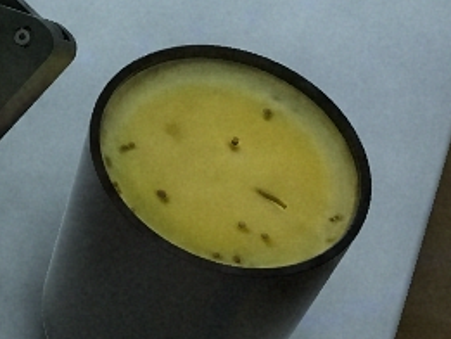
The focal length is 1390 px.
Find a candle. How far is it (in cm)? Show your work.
Pixel: (154, 263)
Endpoints: (79, 159), (307, 309)
Size in pixels = √((307 - 79)² + (309 - 159)²) = 273 px
Physical size ≈ 8.3 cm
Depth = focal length · physical size / size in pixels = 1390 · 8.3 / 273 = 42.3 cm
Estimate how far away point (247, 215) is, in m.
0.421
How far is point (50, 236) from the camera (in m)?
0.519
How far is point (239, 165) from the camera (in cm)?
43.4
